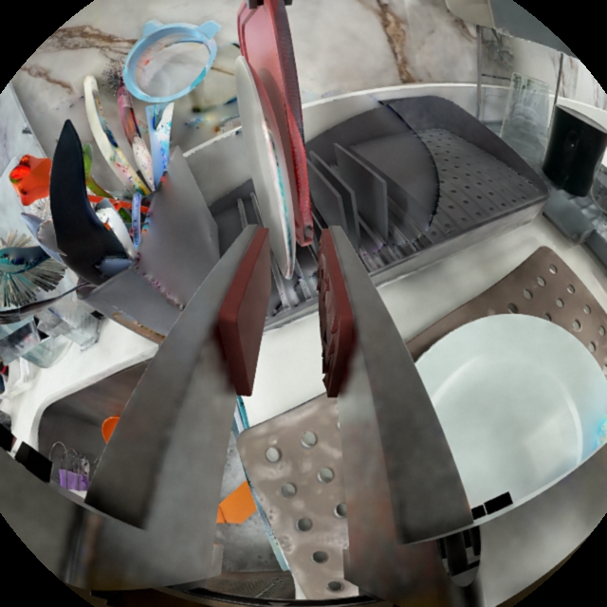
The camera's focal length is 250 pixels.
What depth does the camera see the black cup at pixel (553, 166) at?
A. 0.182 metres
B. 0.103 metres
A
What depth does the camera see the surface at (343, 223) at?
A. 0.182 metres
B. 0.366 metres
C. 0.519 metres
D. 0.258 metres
A
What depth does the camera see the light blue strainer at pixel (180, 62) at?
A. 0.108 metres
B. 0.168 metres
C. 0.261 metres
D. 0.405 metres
B
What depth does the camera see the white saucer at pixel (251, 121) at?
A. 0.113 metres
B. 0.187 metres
B
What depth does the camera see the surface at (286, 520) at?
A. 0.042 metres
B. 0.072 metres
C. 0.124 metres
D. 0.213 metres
C
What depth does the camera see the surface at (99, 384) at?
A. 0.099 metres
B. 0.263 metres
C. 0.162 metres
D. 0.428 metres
B
